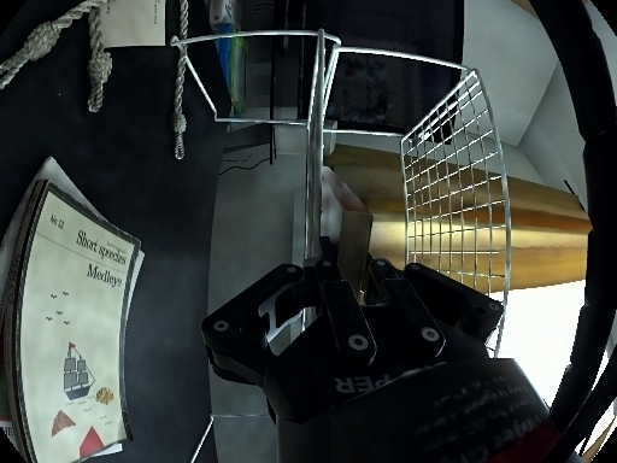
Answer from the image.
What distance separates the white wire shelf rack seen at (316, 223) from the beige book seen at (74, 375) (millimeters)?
approx. 205mm

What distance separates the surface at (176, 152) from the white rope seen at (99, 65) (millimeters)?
approx. 184mm

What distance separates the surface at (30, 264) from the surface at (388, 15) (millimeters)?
approx. 1061mm

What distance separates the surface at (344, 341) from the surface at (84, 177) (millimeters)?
approx. 212mm

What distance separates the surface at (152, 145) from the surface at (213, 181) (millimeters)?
approx. 241mm

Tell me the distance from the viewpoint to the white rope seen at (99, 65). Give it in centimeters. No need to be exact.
approx. 11cm

